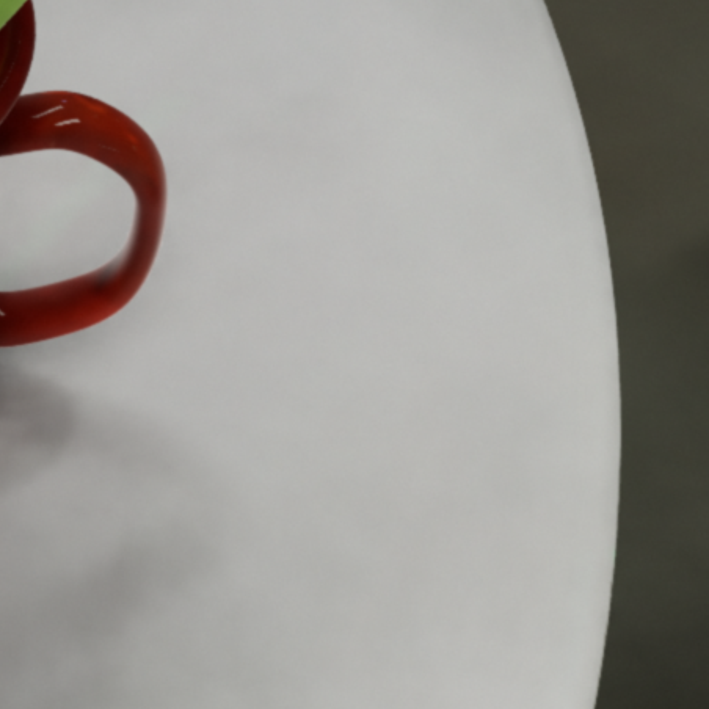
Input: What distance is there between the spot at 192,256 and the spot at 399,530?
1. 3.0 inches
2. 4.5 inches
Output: 1
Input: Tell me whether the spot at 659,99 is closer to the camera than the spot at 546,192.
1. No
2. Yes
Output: 1
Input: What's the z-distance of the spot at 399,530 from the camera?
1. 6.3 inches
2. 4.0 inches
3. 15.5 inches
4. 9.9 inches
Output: 3
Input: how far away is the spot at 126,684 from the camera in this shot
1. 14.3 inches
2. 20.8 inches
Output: 1
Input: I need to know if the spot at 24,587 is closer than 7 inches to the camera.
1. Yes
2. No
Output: 2
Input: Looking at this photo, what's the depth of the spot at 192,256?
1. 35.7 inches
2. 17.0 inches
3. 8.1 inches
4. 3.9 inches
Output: 2
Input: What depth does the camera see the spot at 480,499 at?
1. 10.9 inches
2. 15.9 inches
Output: 2
